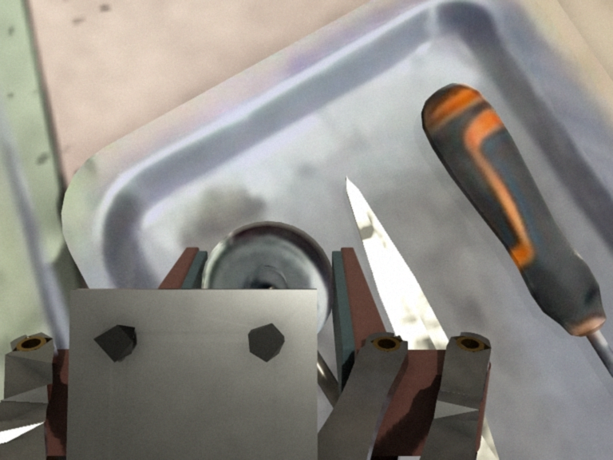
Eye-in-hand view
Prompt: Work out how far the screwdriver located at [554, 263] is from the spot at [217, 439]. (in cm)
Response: roughly 18.0 cm

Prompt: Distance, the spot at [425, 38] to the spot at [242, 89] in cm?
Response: roughly 8.3 cm

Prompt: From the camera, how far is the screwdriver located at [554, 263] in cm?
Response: roughly 20.9 cm

